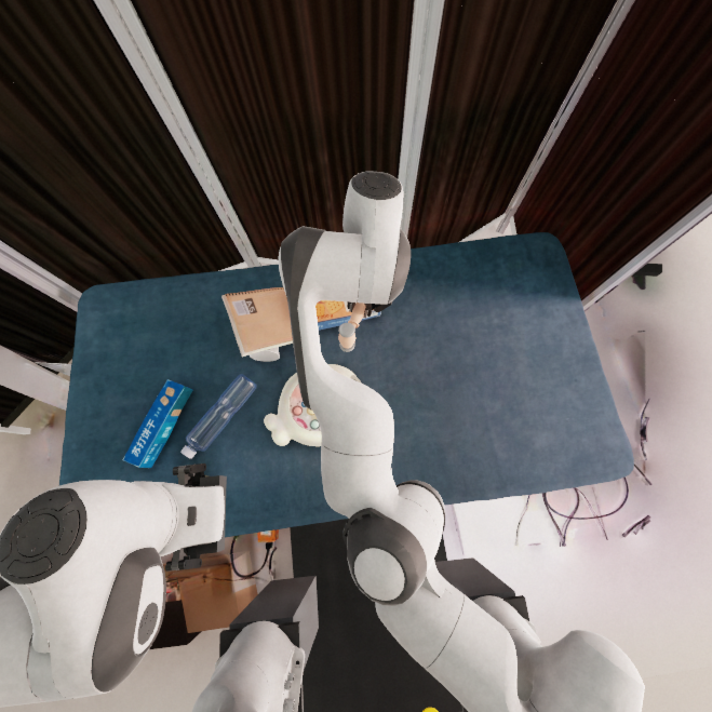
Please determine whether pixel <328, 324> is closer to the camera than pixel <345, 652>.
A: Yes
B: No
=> A
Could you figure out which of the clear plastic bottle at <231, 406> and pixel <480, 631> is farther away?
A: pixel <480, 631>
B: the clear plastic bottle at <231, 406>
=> B
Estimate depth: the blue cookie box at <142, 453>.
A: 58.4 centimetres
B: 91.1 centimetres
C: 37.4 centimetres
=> B
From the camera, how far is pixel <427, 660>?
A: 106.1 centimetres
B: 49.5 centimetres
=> B
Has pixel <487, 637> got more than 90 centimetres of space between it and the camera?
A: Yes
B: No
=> B
